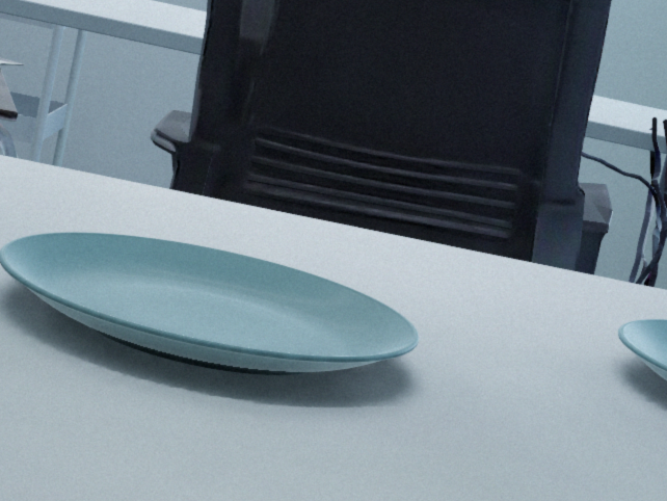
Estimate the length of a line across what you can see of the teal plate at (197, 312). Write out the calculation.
Actual span ≈ 17.4 cm
Edges: (2, 266), (414, 348)
Span in the image = √((414 − 2)² + (348 − 266)²) = 420 px
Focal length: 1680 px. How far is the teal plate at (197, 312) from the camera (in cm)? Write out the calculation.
Depth = focal length × actual span / span in the image = 1680 × 17.4 / 420 = 69.6 cm
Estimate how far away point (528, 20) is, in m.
1.911
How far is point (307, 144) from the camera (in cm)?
194.1
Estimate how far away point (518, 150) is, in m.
1.935
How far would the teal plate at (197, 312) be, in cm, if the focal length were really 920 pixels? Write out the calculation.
Depth = focal length × actual span / span in the image = 920 × 17.4 / 420 = 38.1 cm
